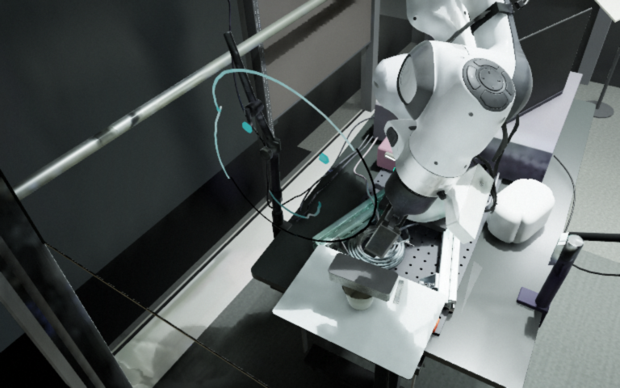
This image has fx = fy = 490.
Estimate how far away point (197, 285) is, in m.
2.05
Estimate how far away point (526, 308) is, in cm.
103.3
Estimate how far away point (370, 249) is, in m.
0.74
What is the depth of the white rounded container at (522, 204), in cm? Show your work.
Physical size ~ 16.5 cm
Endpoints: (506, 242), (534, 180)
Size in pixels = sqrt((534 - 506)**2 + (242 - 180)**2) = 68 px
Distance from the camera = focal length * physical size / size in pixels = 490 * 16.5 / 68 = 118.9 cm
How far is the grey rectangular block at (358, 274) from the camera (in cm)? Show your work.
Physical size ~ 13.2 cm
Endpoints: (330, 264), (394, 288)
Size in pixels = sqrt((394 - 330)**2 + (288 - 264)**2) = 68 px
Distance from the camera = focal length * physical size / size in pixels = 490 * 13.2 / 68 = 95.1 cm
